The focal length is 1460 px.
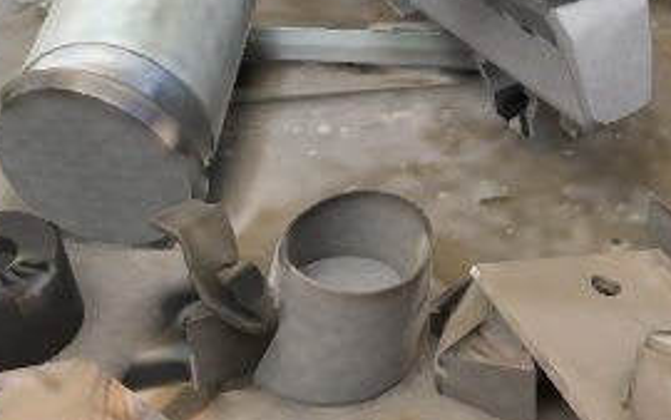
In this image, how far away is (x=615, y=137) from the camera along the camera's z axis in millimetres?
821

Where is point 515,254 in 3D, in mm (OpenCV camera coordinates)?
(94, 23, 757)

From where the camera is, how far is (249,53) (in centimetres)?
90.6

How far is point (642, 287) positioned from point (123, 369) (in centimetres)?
25.6

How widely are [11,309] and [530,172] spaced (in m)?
0.289

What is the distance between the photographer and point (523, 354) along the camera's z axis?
648mm

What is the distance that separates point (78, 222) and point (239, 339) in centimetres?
14.9

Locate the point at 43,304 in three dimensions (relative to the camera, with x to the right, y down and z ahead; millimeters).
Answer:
(-140, 45, 711)

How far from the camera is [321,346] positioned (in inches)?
26.45

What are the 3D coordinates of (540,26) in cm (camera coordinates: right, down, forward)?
(10.3, -9.2, 72.9)

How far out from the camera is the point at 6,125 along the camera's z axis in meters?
0.748

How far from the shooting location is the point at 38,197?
2.555 ft

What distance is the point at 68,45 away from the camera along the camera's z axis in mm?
750

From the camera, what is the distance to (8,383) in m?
0.702

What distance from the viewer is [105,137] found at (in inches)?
28.99
